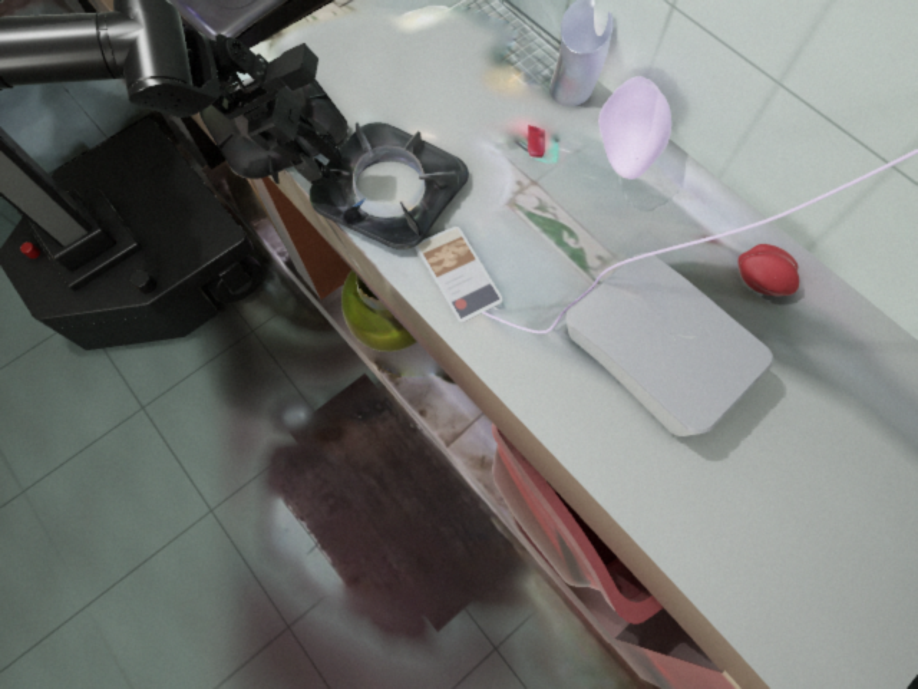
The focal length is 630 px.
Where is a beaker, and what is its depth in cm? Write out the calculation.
Location: (584, 50)
Edge pixels: (559, 49), (605, 58)
Size in pixels = sqrt((605 - 559)^2 + (58 - 49)^2) = 47 px
True size ≈ 8.2 cm
Distance = focal length * true size / size in pixels = 630 * 8.2 / 47 = 109.9 cm
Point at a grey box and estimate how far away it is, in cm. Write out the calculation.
Location: (647, 332)
Edge pixels: (604, 281), (735, 404)
Size in pixels = sqrt((735 - 604)^2 + (404 - 281)^2) = 180 px
True size ≈ 25.8 cm
Distance = focal length * true size / size in pixels = 630 * 25.8 / 180 = 90.3 cm
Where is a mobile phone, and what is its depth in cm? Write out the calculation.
Location: (443, 250)
Edge pixels: (437, 286), (480, 260)
Size in pixels = sqrt((480 - 437)^2 + (286 - 260)^2) = 50 px
True size ≈ 8.6 cm
Distance = focal length * true size / size in pixels = 630 * 8.6 / 50 = 108.4 cm
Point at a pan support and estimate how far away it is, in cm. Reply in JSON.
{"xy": [438, 187], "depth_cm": 108.7}
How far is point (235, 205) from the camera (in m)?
2.033
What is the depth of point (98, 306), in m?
1.740
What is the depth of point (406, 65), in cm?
122.8
